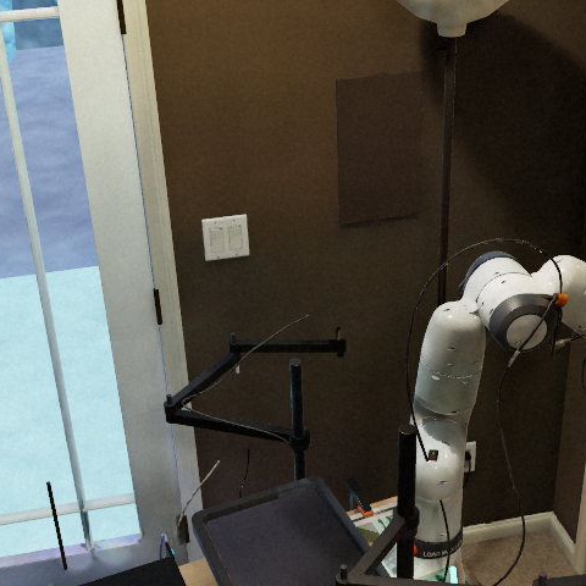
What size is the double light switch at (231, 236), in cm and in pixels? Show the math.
Actual size ≈ 11.1 cm
Edges: (204, 240), (247, 234)
Size in pixels = √((247 - 204)² + (240 - 234)²) = 43 px
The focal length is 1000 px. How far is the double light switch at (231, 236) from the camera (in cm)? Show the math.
Distance = focal length × actual size / size in pixels = 1000 × 11.1 / 43 = 258.1 cm
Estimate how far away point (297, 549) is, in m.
1.872
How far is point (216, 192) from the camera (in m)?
2.444
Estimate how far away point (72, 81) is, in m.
2.246
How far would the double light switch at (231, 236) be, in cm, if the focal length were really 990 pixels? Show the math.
Distance = focal length × actual size / size in pixels = 990 × 11.1 / 43 = 255.6 cm
